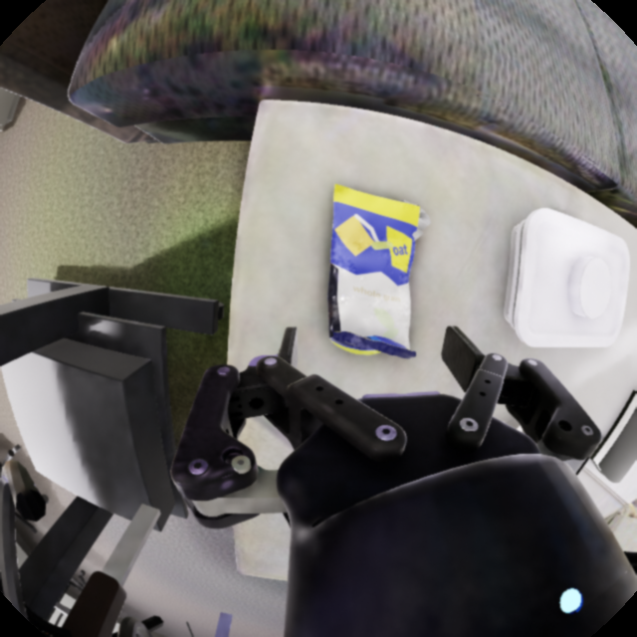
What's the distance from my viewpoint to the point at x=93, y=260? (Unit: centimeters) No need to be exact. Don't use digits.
sixty-three centimetres
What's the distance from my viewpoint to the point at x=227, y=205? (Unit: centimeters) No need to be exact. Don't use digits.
sixty-one centimetres
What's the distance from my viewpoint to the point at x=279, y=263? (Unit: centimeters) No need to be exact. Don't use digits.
twenty centimetres
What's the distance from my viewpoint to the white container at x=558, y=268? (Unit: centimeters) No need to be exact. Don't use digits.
sixteen centimetres
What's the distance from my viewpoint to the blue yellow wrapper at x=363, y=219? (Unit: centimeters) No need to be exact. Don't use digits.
eighteen centimetres
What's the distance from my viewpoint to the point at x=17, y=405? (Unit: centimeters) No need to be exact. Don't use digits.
thirty-nine centimetres
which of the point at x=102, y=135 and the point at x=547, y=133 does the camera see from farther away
the point at x=102, y=135
